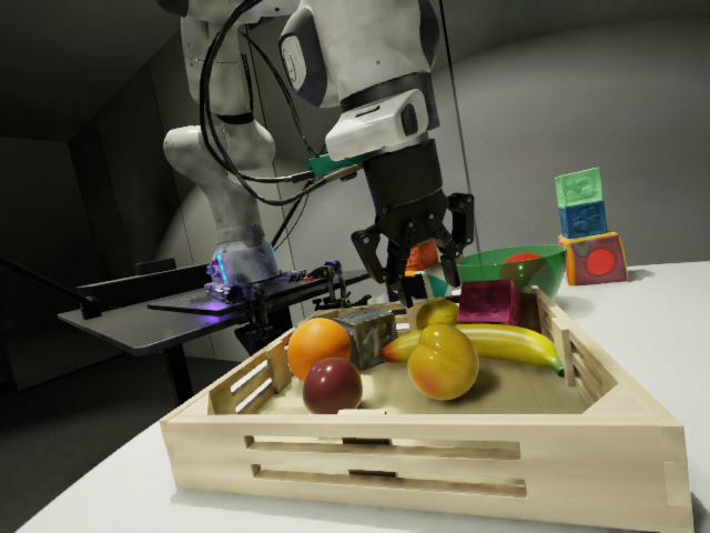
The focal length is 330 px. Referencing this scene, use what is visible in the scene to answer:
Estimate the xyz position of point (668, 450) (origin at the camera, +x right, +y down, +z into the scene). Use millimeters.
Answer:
(136, 79, 142)

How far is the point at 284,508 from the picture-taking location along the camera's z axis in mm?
204

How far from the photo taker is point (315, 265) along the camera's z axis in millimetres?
2134

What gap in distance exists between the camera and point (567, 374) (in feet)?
0.867

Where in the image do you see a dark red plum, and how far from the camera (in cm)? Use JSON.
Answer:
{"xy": [342, 380], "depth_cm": 26.4}

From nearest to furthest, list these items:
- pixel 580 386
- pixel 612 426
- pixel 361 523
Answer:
pixel 612 426, pixel 361 523, pixel 580 386

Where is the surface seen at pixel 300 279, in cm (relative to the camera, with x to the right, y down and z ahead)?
(-14.5, 3.4, 86.3)

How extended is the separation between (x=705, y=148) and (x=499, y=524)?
1.524m

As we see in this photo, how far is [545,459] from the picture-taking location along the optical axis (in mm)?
158

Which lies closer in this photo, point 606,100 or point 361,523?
point 361,523

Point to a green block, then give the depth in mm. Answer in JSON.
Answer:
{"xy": [578, 194], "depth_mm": 539}

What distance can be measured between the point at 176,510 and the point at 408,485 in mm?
159

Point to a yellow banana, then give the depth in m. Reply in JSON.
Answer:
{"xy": [489, 344], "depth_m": 0.322}

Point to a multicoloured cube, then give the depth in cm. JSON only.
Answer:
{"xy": [581, 261], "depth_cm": 53.9}

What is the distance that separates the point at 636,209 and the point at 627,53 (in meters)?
0.546

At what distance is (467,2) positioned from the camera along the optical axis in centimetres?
139.3

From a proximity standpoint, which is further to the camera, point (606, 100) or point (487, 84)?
point (487, 84)

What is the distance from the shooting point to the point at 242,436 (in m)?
0.214

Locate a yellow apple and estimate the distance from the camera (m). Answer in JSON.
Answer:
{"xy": [440, 361], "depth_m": 0.260}

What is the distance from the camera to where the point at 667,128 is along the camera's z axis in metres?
1.132

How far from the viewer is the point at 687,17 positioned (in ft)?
3.480

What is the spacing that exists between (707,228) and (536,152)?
614mm

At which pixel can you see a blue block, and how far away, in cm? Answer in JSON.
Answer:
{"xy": [584, 219], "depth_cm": 54.0}
